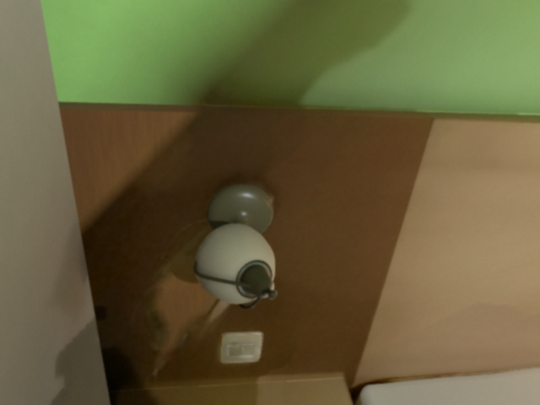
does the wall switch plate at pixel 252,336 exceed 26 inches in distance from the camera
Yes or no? yes
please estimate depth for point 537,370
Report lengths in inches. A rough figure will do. approximately 41 inches
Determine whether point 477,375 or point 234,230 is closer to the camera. point 234,230
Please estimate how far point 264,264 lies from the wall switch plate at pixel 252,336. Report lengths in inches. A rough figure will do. approximately 14 inches
